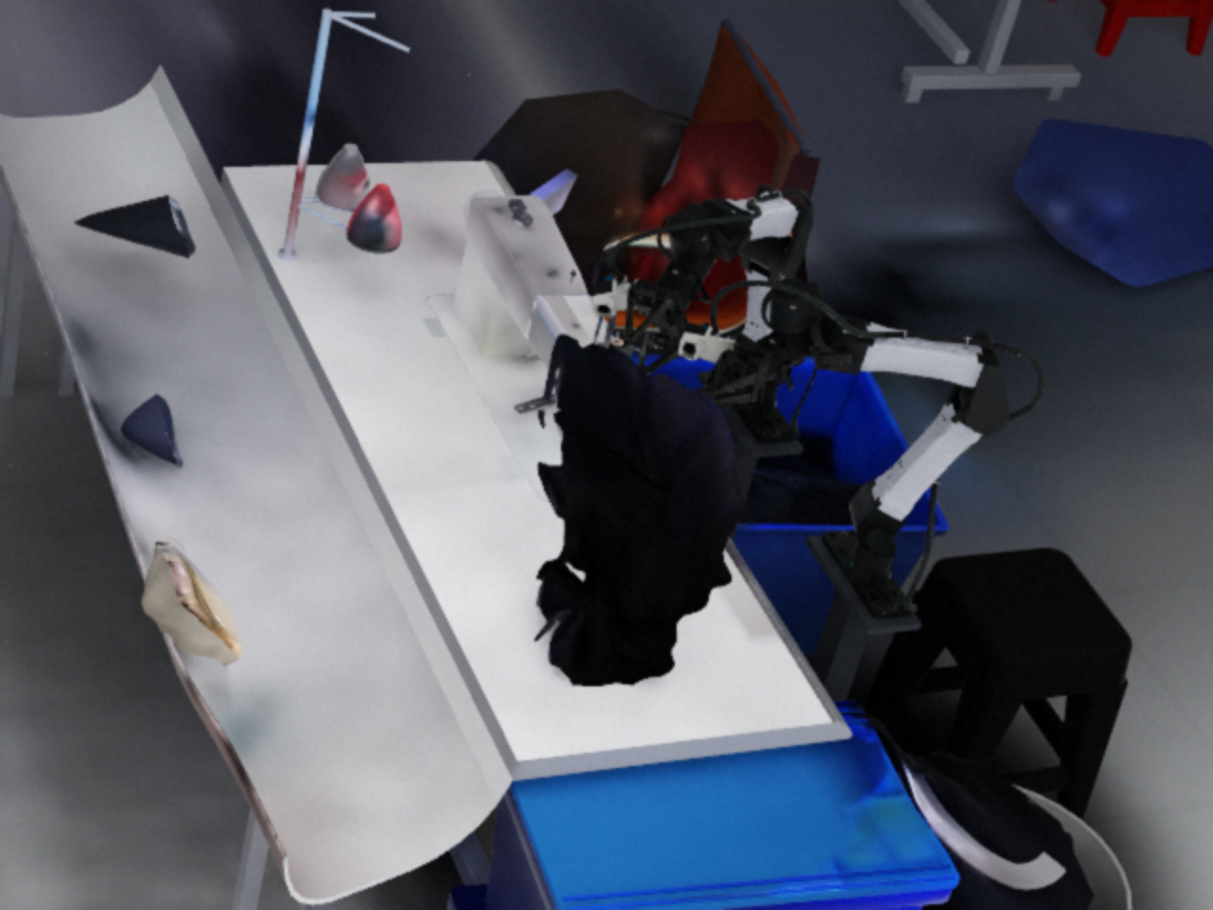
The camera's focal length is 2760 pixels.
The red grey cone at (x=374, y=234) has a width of 8 cm.
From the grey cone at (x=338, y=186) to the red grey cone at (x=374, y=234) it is 12 cm.
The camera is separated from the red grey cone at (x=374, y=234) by 453 cm.
